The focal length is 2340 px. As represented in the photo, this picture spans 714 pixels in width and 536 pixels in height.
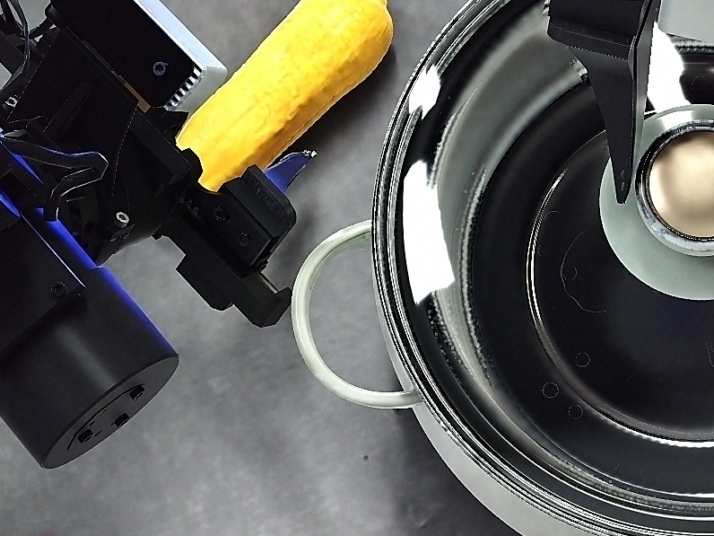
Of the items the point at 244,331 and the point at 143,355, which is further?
the point at 244,331

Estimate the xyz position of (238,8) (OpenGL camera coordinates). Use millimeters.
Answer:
(-52, 113, -1017)

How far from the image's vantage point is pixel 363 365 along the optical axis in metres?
0.98

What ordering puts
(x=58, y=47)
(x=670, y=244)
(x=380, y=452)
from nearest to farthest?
(x=670, y=244) < (x=58, y=47) < (x=380, y=452)

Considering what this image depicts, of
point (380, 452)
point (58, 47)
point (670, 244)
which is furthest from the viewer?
point (380, 452)

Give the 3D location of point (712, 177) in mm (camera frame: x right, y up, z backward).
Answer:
(119, 30, -784)

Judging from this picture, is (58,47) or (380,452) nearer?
(58,47)

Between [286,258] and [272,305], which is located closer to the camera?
[272,305]

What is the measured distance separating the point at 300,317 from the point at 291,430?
12.7cm

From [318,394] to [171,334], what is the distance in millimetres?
68

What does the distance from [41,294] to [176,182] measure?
0.11 m

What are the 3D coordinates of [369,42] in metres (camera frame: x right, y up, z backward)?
(0.005, 0.094, -0.974)

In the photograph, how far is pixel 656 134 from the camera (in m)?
0.82

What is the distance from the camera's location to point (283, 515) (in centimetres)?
97.1

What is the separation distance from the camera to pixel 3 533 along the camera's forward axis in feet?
3.22

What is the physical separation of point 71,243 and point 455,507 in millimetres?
226

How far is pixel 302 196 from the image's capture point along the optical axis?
997mm

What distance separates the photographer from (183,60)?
82.5cm

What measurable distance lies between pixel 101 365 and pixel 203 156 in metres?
0.19

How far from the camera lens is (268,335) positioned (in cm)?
98.7

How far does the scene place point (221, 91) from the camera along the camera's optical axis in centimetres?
97.7

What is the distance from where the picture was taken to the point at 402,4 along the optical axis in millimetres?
1010
